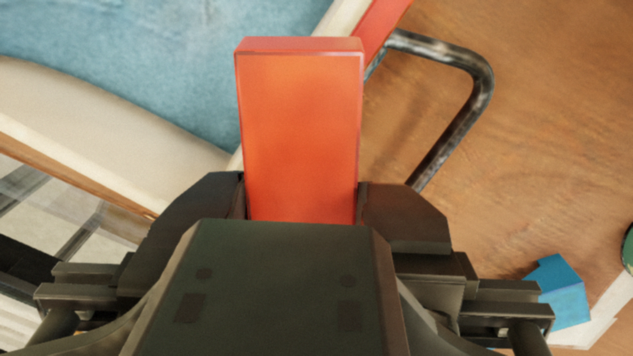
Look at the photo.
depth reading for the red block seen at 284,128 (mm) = 105
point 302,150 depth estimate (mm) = 107
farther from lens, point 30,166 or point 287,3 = point 30,166
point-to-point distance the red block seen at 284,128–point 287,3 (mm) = 82
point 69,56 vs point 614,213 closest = point 69,56
